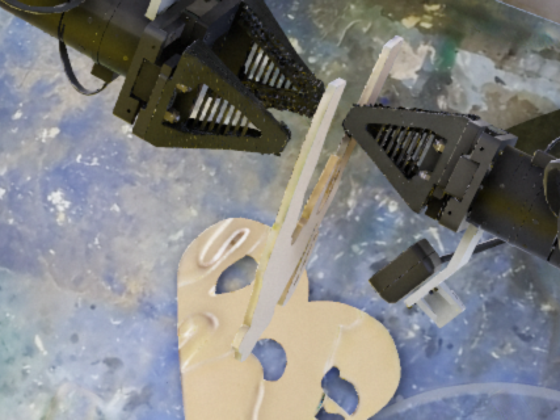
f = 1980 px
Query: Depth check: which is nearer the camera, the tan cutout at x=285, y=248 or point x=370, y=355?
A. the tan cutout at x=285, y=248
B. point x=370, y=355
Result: A.
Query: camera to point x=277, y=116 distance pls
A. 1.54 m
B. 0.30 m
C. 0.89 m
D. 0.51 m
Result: A.
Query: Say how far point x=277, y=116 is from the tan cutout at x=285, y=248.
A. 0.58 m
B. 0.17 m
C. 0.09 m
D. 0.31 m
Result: D.
